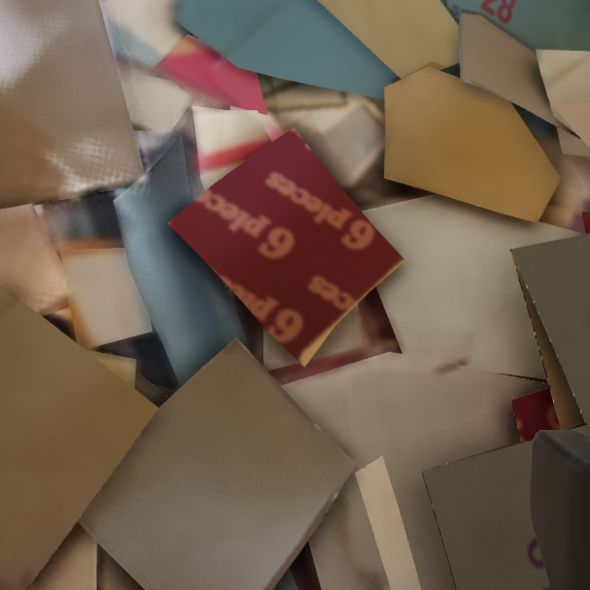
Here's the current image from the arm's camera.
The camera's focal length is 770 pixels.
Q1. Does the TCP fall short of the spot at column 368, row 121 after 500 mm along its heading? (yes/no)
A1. no

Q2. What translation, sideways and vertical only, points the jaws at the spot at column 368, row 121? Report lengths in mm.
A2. right 28 mm, then up 42 mm

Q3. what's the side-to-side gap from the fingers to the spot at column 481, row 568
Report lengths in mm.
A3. right 62 mm

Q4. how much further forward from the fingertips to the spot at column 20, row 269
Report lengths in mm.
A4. about 218 mm

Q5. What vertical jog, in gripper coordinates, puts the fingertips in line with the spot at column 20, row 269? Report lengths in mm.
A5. down 17 mm

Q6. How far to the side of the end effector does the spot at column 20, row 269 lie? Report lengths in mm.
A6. left 114 mm

